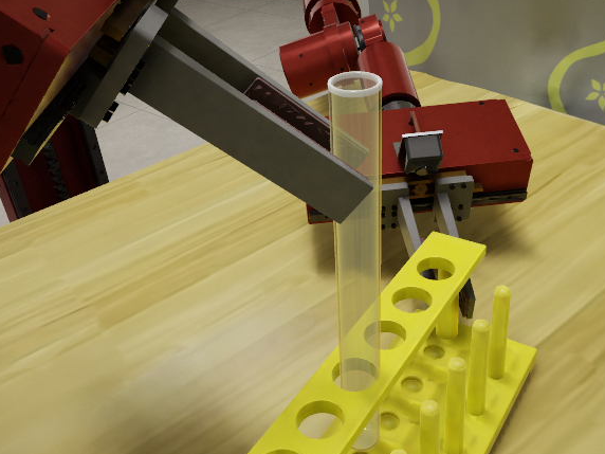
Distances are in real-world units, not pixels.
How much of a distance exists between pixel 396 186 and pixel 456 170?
47mm

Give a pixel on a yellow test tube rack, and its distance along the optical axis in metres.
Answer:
[447, 423], 0.353 metres

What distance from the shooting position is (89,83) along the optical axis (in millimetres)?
213

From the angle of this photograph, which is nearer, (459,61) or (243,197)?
(243,197)

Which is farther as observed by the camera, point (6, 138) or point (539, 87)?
point (539, 87)

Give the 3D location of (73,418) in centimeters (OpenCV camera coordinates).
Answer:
(-14.2, 11.9, 42.7)

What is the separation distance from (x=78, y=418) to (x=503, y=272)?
0.314m

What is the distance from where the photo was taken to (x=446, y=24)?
782 mm

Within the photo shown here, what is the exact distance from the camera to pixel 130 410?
429 millimetres

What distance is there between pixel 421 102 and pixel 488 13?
0.387 feet

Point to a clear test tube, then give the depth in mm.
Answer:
(363,258), 282 mm

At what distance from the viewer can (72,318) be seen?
1.674 ft

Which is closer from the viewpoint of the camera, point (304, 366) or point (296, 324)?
point (304, 366)

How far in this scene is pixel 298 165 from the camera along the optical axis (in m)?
0.250

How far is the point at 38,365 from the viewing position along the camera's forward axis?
0.470 m

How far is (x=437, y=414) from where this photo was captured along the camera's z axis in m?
0.309

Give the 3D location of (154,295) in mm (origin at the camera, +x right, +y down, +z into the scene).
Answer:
(-112, 52, 524)

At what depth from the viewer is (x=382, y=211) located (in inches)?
19.02

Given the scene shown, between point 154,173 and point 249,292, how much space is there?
0.755 ft
